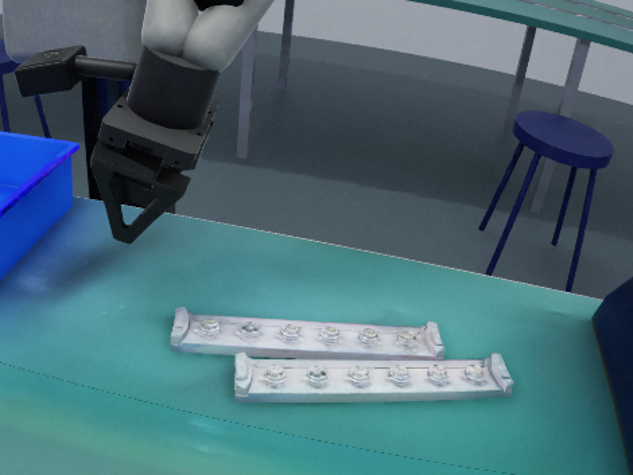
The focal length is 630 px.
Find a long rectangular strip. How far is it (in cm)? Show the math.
Position in the image: (342, 338)
Endpoints: (172, 329), (442, 344)
Span in the image = sqrt((442 - 172)**2 + (344 - 329)**2) = 270 px
Real span ~ 21.6 cm
Distance from the camera = focal length * real span / span in the image = 630 * 21.6 / 270 = 50.4 cm
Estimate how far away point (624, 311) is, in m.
0.48
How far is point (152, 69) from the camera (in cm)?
38.0
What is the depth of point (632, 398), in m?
0.43
